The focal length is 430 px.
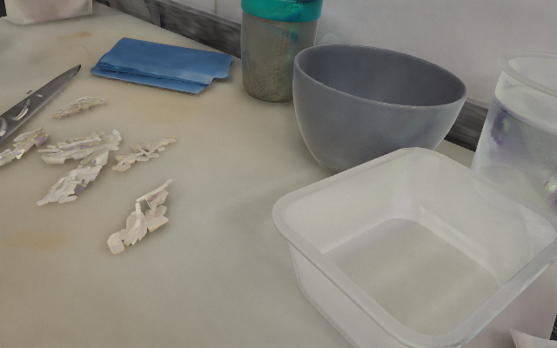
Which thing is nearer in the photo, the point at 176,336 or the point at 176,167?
the point at 176,336

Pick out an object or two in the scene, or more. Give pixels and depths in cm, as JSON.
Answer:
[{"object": "food scraps", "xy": [132, 234], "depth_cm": 28.0}, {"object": "folded blue cloth", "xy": [164, 60], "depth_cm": 52.1}, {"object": "grey bowl", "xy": [368, 103], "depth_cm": 29.7}, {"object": "empty rectangular container", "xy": [388, 242], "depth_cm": 30.7}]

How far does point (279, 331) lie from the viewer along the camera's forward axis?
0.237 m

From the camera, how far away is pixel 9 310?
0.230m

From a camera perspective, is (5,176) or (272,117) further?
(272,117)

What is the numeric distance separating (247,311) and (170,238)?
3.06 inches

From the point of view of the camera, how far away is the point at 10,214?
0.954 ft

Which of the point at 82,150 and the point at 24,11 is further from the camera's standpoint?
the point at 24,11

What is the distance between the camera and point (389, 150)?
320mm

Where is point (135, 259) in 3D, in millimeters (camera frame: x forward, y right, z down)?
(269, -90, 54)

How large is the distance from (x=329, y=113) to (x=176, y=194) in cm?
13.2

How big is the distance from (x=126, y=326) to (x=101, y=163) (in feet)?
0.523

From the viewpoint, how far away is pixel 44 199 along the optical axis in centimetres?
30.3

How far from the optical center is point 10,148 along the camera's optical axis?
356 millimetres

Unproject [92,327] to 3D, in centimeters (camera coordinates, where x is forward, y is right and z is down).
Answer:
(22.7, -9.9, 8.2)

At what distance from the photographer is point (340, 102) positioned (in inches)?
12.03

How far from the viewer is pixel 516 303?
0.273 metres

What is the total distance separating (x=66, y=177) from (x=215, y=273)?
5.68 inches
